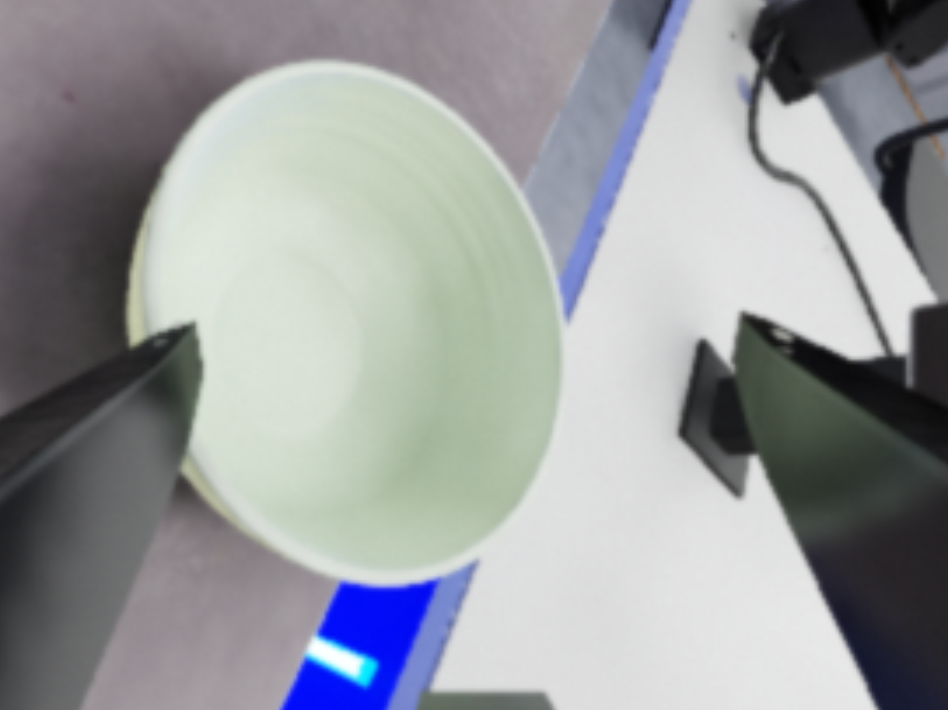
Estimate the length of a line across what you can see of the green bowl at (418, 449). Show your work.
True span ≈ 13.2 cm
Edge pixels: (250, 77), (451, 573)
Apparent span = √((451 - 250)² + (573 - 77)²) = 535 px
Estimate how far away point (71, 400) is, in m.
0.104
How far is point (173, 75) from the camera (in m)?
0.244
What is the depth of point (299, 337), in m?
0.246
